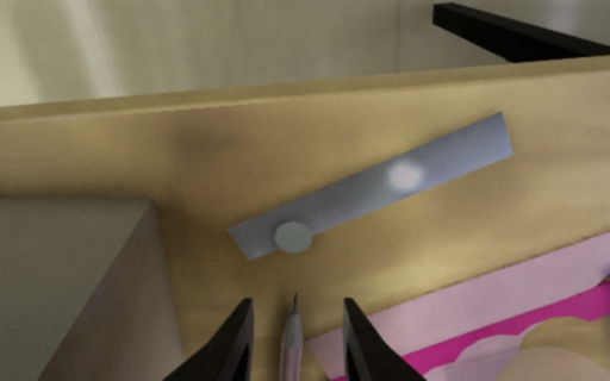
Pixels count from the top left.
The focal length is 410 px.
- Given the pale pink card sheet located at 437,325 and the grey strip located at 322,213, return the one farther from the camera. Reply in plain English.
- Of the pale pink card sheet located at 437,325 and the grey strip located at 322,213, the one farther from the camera is the pale pink card sheet.
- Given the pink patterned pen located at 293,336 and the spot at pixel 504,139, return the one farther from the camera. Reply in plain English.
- Of the pink patterned pen located at 293,336 and the spot at pixel 504,139, the one farther from the camera is the pink patterned pen located at 293,336.
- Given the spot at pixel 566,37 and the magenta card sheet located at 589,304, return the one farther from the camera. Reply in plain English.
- Of the spot at pixel 566,37 and the magenta card sheet located at 589,304, the one farther from the camera is the spot at pixel 566,37.
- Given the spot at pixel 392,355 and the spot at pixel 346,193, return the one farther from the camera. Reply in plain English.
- Of the spot at pixel 392,355 and the spot at pixel 346,193, the one farther from the camera is the spot at pixel 346,193.
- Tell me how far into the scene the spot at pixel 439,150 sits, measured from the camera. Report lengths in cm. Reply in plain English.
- The camera sees the spot at pixel 439,150 at a depth of 15.5 cm.
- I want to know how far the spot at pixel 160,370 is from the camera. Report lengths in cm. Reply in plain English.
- The distance from the camera to the spot at pixel 160,370 is 17.8 cm.
